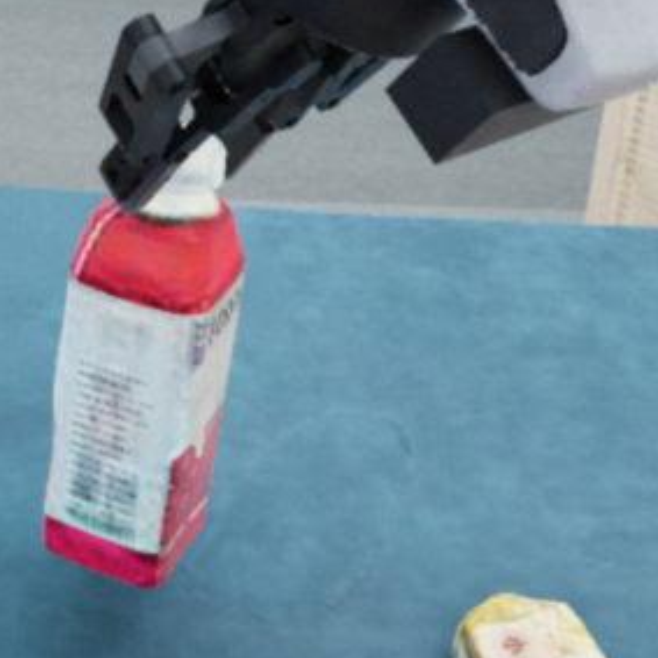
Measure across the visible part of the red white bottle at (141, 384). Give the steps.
Real size ≈ 7.2 cm
Edge pixels: (55, 371), (225, 397)
Size in the image = √((225 - 55)² + (397 - 371)²) = 172 px
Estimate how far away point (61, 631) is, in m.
0.605
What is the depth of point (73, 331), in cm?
53.7
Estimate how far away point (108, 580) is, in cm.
63.5
